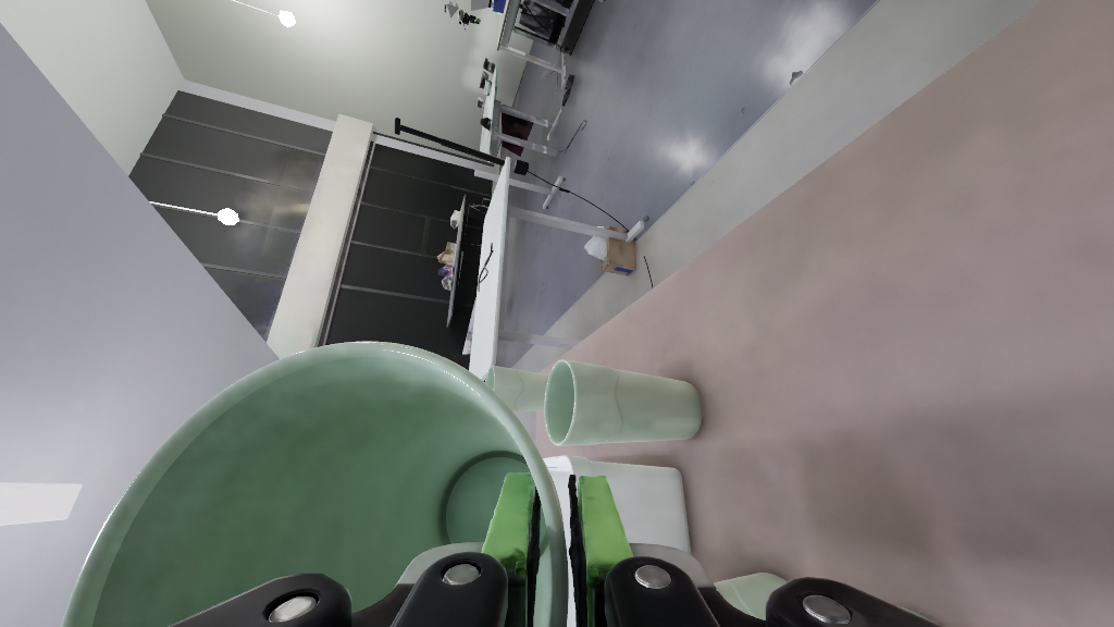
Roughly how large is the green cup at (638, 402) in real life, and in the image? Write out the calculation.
Physical size ~ 17.6 cm
Endpoints: (543, 402), (701, 402)
Size in pixels = 701 - 543 = 158 px
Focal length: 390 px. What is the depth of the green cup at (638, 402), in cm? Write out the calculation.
Depth = focal length * physical size / size in pixels = 390 * 17.6 / 158 = 43.4 cm
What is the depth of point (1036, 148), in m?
0.220
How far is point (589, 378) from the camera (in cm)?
38.8
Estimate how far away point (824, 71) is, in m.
1.378
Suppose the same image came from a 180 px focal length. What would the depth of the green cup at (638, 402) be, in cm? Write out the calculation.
Depth = focal length * physical size / size in pixels = 180 * 17.6 / 158 = 20.1 cm
